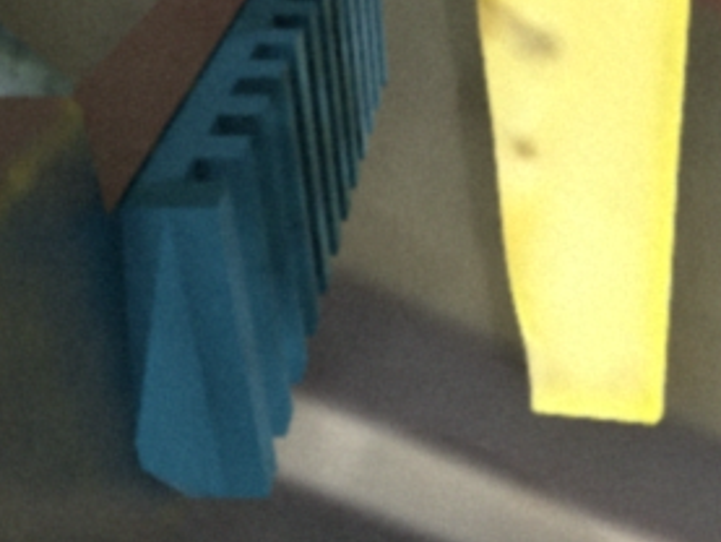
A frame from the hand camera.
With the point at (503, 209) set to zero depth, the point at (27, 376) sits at -6.2 cm.
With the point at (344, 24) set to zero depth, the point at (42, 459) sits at -3.2 cm.
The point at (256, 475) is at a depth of 5.2 cm.
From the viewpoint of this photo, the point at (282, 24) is 6.1 cm away.
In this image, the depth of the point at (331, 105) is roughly 6.8 cm.
